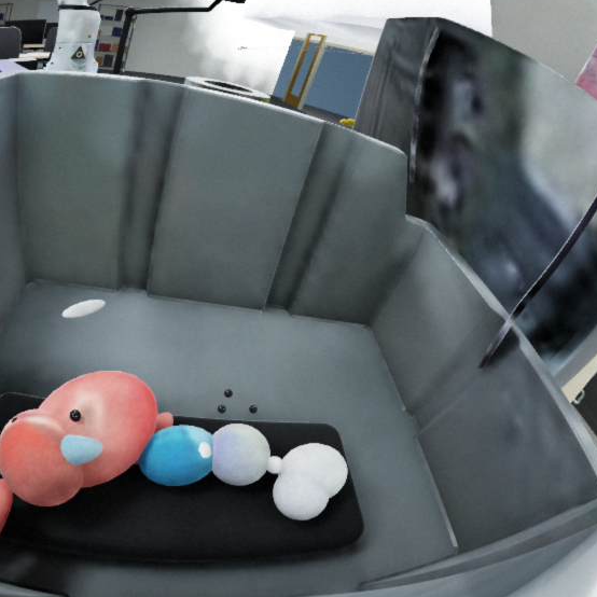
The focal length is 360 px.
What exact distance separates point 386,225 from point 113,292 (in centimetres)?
21.9

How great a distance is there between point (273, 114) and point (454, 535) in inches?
11.61

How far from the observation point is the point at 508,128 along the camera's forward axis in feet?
0.69

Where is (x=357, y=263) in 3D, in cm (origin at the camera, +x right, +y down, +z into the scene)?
(4.8, -2.8, 28.5)

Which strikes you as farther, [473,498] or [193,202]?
[193,202]

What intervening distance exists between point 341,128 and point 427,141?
102 millimetres

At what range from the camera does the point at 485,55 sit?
19.9 centimetres

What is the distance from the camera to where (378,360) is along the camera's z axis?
0.30m

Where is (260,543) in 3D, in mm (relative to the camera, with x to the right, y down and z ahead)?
(-16, 104, 126)

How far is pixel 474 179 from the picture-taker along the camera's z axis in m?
0.25

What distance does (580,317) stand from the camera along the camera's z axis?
7.71 inches

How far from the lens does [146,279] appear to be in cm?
26.3

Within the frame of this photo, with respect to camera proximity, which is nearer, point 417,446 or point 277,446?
point 277,446

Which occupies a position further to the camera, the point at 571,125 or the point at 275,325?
the point at 275,325

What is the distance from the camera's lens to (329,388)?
254 millimetres

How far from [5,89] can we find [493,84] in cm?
32.8

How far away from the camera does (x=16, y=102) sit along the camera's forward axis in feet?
0.49

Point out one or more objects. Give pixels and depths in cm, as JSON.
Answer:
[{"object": "white lumpy toy", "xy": [294, 485], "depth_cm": 13.1}, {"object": "coral-red plush animal", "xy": [108, 434], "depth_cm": 10.8}]
